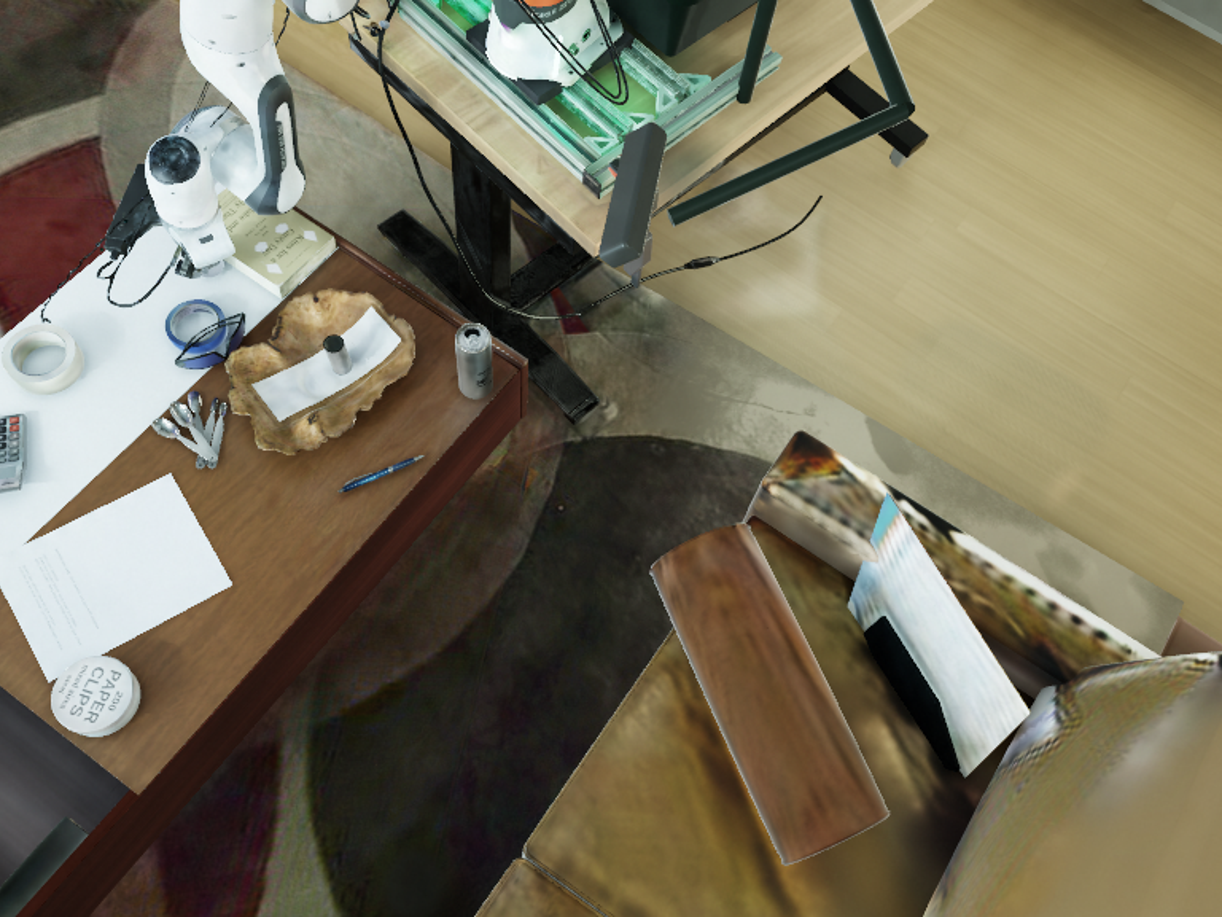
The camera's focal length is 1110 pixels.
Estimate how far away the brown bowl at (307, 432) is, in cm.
182.9
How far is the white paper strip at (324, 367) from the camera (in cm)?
179.1
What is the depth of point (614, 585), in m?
2.192
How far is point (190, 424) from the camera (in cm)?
178.0
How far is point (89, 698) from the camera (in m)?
1.550
